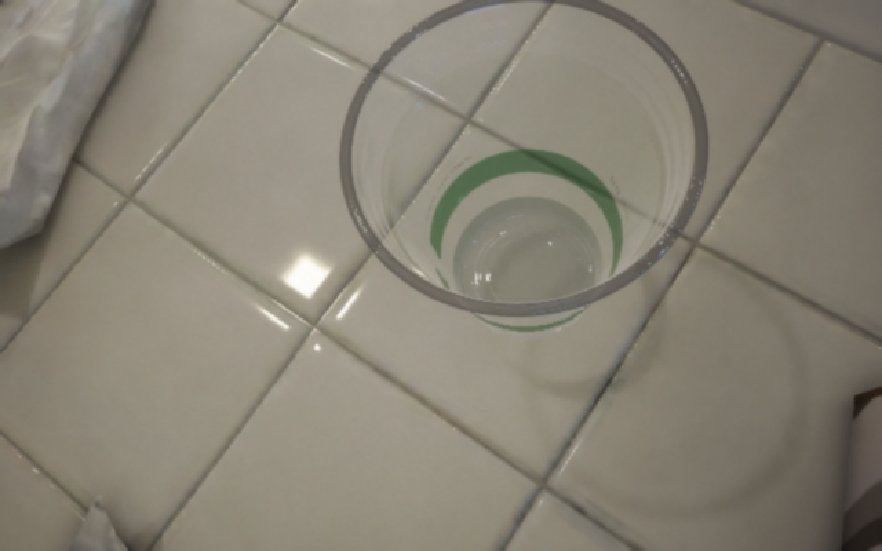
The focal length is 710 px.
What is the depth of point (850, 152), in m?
0.285
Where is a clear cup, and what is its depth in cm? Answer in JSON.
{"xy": [509, 102], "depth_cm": 23.3}
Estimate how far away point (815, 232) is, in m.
0.277
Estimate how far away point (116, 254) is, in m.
0.317
